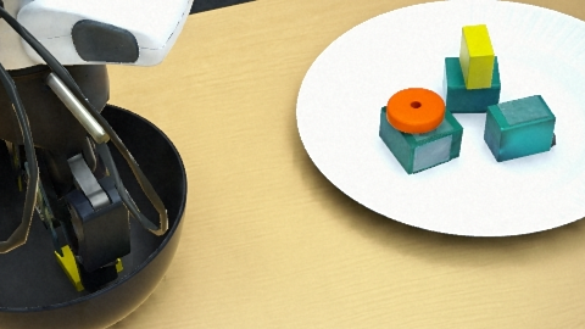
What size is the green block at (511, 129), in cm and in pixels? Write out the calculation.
Physical size ≈ 4.6 cm
Edge pixels: (484, 136), (555, 119)
Size in the image = √((555 - 484)² + (136 - 119)²) = 73 px
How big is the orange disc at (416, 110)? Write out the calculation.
Physical size ≈ 3.6 cm
Edge pixels: (386, 110), (444, 110)
Size in the image = 444 - 386 = 58 px
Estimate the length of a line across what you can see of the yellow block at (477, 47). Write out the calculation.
Physical size ≈ 4.2 cm
Edge pixels: (477, 24), (477, 88)
Size in the image = 88 - 24 = 64 px
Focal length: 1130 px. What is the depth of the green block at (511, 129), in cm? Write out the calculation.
Distance from the camera = focal length × physical size / size in the image = 1130 × 4.6 / 73 = 71.2 cm
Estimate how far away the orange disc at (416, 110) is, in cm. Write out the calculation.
Distance from the camera = focal length × physical size / size in the image = 1130 × 3.6 / 58 = 70.1 cm
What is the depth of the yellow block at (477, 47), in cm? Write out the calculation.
Distance from the camera = focal length × physical size / size in the image = 1130 × 4.2 / 64 = 74.2 cm
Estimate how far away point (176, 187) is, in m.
0.687
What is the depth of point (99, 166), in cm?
62.8
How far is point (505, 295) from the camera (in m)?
0.656
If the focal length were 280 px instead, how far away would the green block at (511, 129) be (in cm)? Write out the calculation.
Distance from the camera = focal length × physical size / size in the image = 280 × 4.6 / 73 = 17.6 cm
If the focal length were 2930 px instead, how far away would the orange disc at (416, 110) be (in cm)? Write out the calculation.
Distance from the camera = focal length × physical size / size in the image = 2930 × 3.6 / 58 = 181.9 cm
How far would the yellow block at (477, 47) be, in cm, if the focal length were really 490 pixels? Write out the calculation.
Distance from the camera = focal length × physical size / size in the image = 490 × 4.2 / 64 = 32.2 cm
